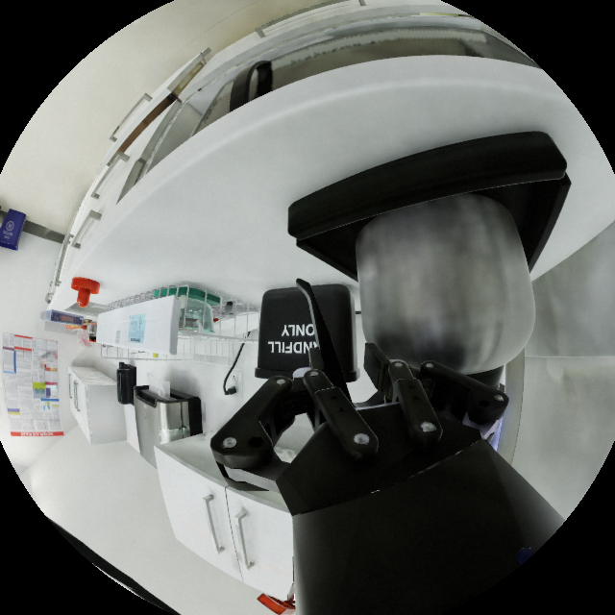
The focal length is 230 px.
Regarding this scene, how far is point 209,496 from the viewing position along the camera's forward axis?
0.410 metres

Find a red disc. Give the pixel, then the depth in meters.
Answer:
(91, 285), 0.331 meters

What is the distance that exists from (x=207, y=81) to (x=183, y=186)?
1.452 ft

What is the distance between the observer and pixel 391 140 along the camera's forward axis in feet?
0.334

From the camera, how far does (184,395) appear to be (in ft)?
2.870

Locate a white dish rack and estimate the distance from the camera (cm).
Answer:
(153, 328), 35.3 cm

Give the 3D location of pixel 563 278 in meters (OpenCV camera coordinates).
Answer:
(0.406, -0.047, 0.200)

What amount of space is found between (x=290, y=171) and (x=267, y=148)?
2.5 cm

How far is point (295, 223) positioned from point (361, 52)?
26.1cm

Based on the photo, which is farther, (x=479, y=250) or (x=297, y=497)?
(x=479, y=250)

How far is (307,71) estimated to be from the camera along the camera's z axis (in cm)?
17.3

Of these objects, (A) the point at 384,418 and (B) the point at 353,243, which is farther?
(B) the point at 353,243

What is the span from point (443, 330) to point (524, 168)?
10.6 cm

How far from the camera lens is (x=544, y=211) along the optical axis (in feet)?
0.306

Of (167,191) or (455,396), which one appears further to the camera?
(167,191)

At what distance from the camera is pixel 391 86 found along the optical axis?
0.067 metres

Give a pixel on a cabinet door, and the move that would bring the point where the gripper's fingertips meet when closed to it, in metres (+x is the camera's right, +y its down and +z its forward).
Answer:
(189, 491), offset (-0.369, 0.500, 0.289)

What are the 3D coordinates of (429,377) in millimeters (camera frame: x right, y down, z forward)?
(68, 39, 113)

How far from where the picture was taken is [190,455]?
1.835 ft

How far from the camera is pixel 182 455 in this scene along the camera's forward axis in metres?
0.539
